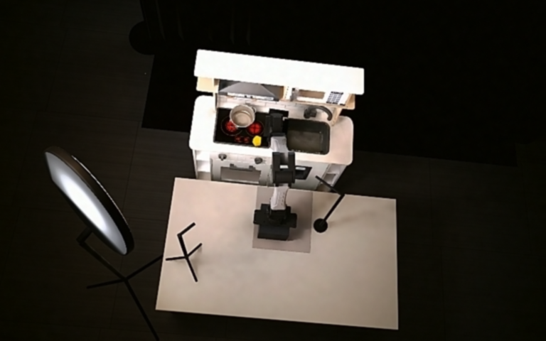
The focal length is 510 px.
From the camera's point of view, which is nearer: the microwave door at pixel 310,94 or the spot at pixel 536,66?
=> The microwave door at pixel 310,94, it seems.
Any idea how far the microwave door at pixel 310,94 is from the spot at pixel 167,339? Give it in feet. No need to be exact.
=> It comes to 5 ft.
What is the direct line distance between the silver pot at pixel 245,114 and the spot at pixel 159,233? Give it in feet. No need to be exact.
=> Roughly 3 ft.
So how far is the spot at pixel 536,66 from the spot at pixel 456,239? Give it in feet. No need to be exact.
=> Somewhere around 4 ft.
